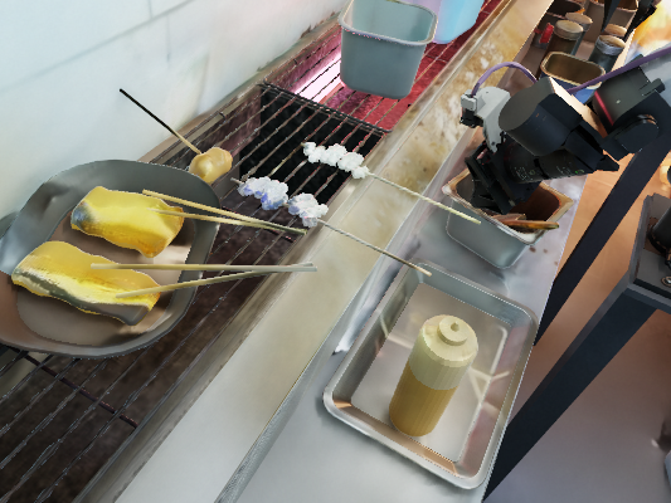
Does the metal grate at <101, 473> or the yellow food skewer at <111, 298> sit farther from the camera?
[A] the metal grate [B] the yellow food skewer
B
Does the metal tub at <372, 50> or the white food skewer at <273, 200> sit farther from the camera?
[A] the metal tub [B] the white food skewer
A
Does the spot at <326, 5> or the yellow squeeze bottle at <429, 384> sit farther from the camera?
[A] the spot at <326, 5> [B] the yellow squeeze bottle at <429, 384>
A
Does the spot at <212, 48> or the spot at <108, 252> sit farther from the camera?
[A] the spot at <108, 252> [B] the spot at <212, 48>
B
